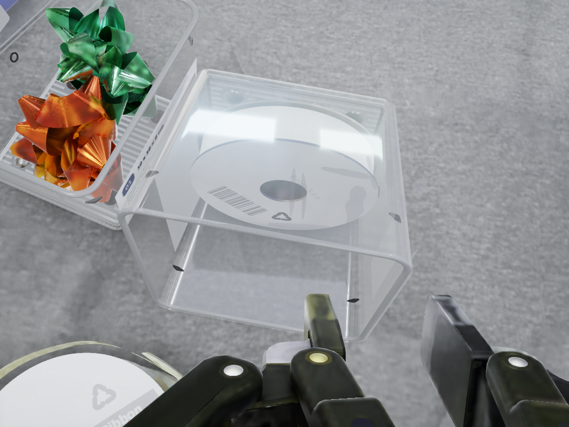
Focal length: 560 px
depth to the clear bin located at (232, 239) - 0.28 m.
depth to the green bow located at (95, 46) - 0.25 m.
depth to the surface at (461, 248) - 0.28 m.
